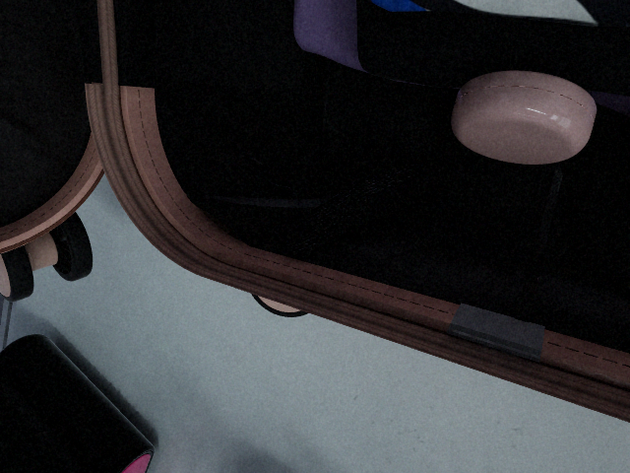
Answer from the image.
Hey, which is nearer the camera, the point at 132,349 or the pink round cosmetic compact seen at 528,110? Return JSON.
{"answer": "pink round cosmetic compact seen at 528,110"}
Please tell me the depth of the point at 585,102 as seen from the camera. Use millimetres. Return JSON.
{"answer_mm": 172}
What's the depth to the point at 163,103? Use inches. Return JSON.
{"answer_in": 9.5}
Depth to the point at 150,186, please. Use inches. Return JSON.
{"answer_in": 8.9}
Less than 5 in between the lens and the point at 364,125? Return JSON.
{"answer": false}
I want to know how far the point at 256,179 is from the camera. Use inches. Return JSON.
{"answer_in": 10.1}
